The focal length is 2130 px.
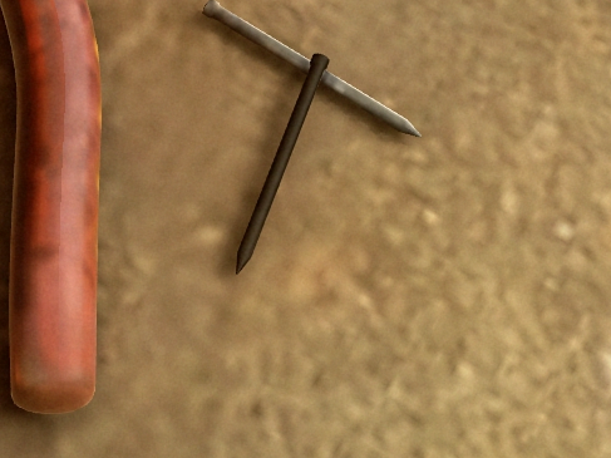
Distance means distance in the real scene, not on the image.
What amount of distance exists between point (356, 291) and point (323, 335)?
0.011 metres

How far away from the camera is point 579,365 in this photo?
40.1 centimetres

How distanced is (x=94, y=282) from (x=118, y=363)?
0.018 metres

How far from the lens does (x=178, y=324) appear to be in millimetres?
386

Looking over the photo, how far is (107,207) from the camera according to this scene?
1.287 feet

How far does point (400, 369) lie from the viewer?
0.393 meters

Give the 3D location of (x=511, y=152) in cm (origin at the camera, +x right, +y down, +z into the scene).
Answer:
(4.0, -1.5, 41.7)

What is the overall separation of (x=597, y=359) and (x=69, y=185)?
0.348 ft

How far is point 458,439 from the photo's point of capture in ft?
1.279

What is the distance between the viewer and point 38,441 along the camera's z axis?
0.371m

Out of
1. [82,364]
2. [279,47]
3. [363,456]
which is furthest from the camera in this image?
[279,47]

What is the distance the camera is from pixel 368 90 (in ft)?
1.361

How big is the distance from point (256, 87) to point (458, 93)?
41 millimetres

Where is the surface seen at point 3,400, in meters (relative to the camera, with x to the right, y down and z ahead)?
(-0.053, 0.030, 0.373)

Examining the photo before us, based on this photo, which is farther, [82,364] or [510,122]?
[510,122]

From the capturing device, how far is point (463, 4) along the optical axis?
16.86 inches

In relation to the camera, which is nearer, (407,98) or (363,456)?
(363,456)
